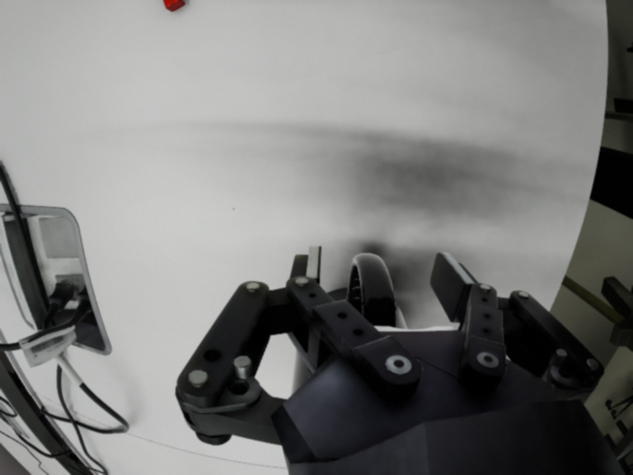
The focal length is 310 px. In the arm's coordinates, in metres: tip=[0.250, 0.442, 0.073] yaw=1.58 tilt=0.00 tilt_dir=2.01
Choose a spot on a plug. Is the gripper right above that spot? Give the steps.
Plug: at (58, 299)
Going straight down, the gripper lands at: (375, 254)
Offset right in the picture ~ -0.303 m
Offset up in the picture ~ -0.092 m
Picture right, in the arm's axes = (cos(yaw), sin(yaw)) = (cos(1.58), sin(1.58)) = (-0.009, 1.000)
Picture up, in the arm's axes = (-sin(yaw), cos(yaw)) = (-1.000, -0.009)
Move = offset right * picture right + offset up * picture up = -0.303 * (-0.009, 1.000) + (-0.092) * (-1.000, -0.009) = (0.095, -0.302) m
Goal = tip + move = (0.250, 0.442) + (0.095, -0.302) = (0.345, 0.140) m
Distance to move = sqrt(0.095**2 + (-0.302)**2) = 0.317 m
Lined up (within 0.02 m)? 0.317 >= 0.02, so no
